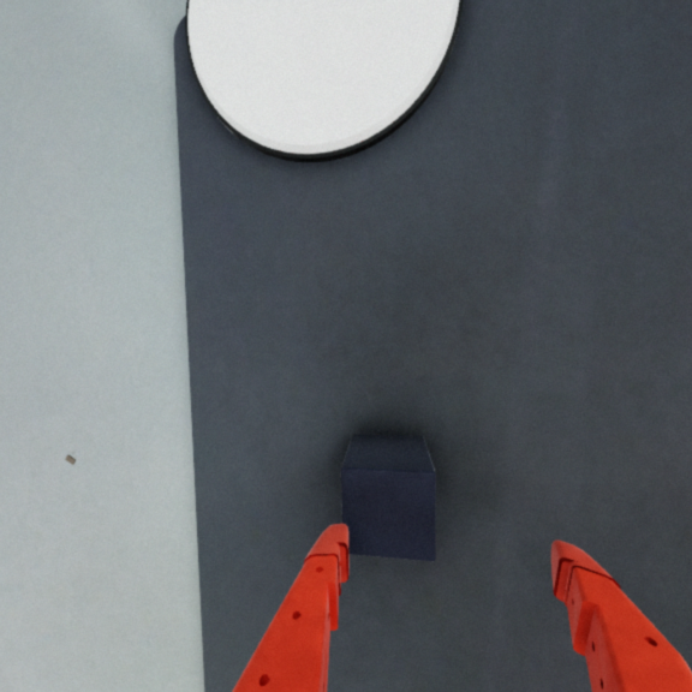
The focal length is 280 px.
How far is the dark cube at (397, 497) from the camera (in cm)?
8.5
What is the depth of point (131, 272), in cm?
13.1
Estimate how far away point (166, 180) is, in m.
0.127
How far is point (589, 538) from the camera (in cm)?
11.0
